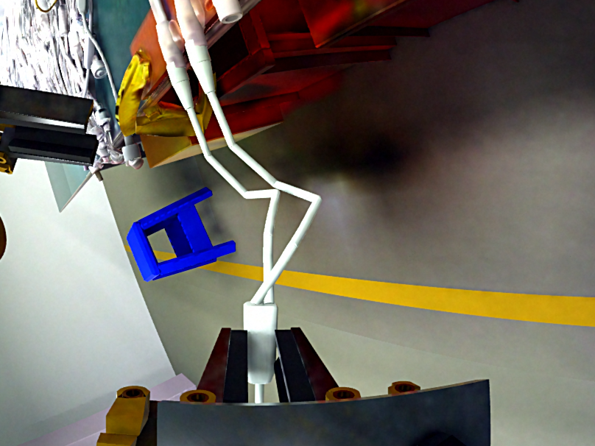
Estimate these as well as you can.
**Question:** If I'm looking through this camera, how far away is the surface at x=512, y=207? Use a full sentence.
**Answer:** The camera is separated from the surface at x=512, y=207 by 82 cm.

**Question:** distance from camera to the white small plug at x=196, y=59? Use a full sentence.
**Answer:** The white small plug at x=196, y=59 lies at roughly 20 cm from the camera.

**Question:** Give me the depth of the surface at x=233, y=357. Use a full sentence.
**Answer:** The surface at x=233, y=357 appears at a camera distance of 14 cm.

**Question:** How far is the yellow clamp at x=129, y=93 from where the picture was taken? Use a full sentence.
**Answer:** From the lens, the yellow clamp at x=129, y=93 is about 29 cm away.

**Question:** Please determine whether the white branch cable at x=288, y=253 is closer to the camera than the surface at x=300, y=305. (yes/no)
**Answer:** Yes.

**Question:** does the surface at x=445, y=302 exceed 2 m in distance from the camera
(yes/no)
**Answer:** No.

